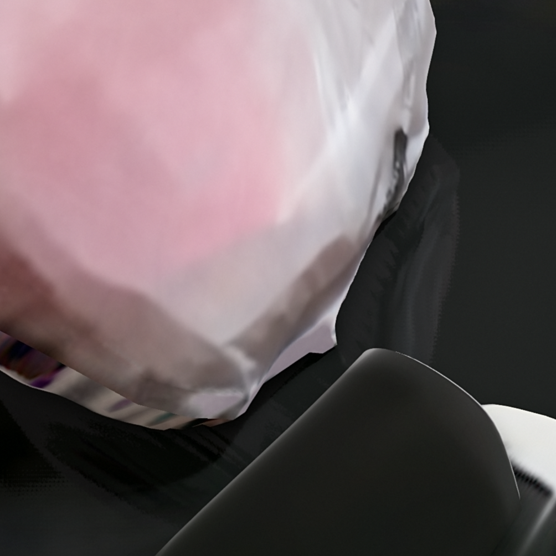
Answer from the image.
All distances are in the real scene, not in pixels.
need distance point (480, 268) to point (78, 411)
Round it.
14 centimetres
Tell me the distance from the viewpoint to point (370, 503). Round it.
13 centimetres
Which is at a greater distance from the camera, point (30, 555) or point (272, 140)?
point (30, 555)
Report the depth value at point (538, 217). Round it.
25 centimetres
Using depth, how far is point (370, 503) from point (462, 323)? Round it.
11 centimetres
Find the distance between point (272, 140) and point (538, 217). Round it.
11 centimetres
